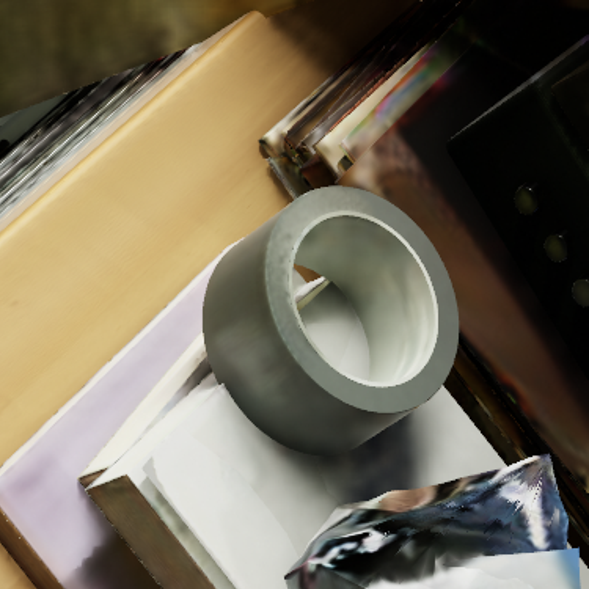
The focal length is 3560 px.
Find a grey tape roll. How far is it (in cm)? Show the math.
Location: (332, 412)
Endpoints: (259, 226), (403, 417)
Size in pixels = sqrt((403 - 259)^2 + (417 - 226)^2) = 239 px
Real size: about 10.3 cm
Distance from the camera = focal length * real size / size in pixels = 3560 * 10.3 / 239 = 153.4 cm
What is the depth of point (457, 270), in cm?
165.4
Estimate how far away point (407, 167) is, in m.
1.66
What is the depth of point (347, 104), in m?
1.70
